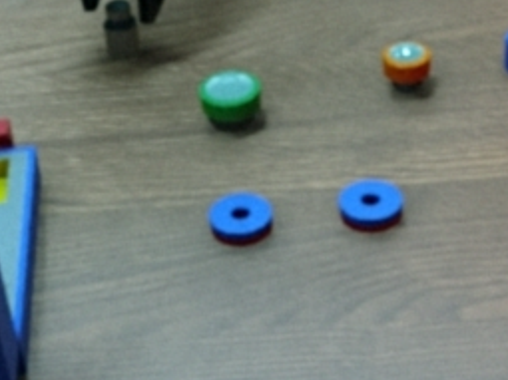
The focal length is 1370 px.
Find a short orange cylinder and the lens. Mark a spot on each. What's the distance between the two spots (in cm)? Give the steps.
Short orange cylinder: pixel (407, 60), depth: about 91.7 cm
Lens: pixel (228, 110), depth: about 90.3 cm
Difference across the image: about 12.5 cm
Depth difference = 91.7 - 90.3 = 1.4 cm
Straight-line distance = sqrt(difference across the image^2 + depth difference^2) = sqrt(12.5^2 + 1.4^2) = 12.6 cm
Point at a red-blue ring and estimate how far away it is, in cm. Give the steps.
Pixel: (232, 219)
Edges: (209, 219), (272, 219)
Apparent size = 272 - 209 = 63 px
True size: about 3.8 cm
Depth = focal length * true size / apparent size = 1370 * 3.8 / 63 = 82.6 cm
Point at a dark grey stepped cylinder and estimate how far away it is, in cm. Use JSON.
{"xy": [130, 44], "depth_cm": 100.3}
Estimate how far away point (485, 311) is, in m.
0.758
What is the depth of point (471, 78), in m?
0.943
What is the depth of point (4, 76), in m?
1.011
